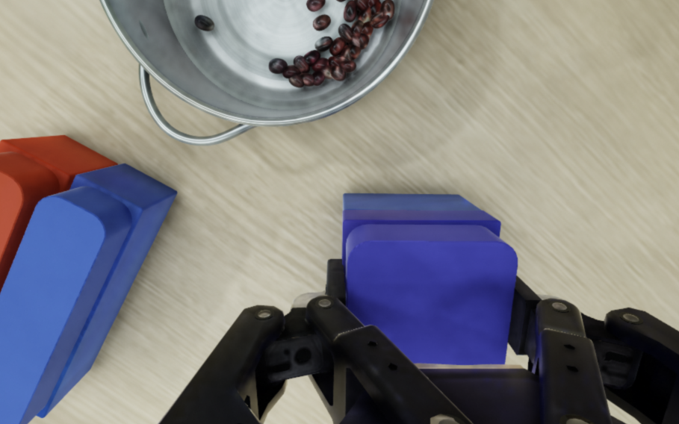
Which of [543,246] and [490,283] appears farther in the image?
[543,246]

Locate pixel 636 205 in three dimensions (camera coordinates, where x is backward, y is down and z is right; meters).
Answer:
(-0.209, -0.003, 0.161)

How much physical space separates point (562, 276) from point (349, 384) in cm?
17.3

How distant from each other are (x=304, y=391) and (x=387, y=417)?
0.173m

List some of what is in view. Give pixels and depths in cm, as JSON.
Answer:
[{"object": "blue block", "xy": [13, 364], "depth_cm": 16.3}]

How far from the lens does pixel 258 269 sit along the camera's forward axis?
21.6 centimetres

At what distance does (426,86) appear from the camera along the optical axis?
193 mm

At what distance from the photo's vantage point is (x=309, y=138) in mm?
199

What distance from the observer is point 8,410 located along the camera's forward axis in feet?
0.553

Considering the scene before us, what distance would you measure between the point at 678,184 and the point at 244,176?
0.231 meters

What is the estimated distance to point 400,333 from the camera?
0.467 feet

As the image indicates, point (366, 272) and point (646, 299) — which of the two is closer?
point (366, 272)

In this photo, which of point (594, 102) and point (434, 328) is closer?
point (434, 328)

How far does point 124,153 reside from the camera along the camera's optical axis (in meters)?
0.200

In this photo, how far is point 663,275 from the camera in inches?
8.65

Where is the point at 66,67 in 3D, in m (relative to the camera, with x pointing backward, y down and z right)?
(-0.189, -0.071, -0.135)

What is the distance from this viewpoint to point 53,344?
161 millimetres

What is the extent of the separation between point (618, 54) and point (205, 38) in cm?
20.2
